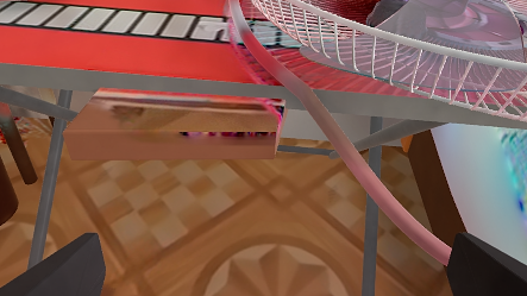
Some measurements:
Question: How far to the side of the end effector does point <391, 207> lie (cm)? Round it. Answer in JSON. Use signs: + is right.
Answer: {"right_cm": 7}

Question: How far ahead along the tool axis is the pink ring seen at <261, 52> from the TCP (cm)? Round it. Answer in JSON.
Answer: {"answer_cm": 18}

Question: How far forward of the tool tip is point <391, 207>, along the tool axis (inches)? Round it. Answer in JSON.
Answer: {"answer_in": 4}

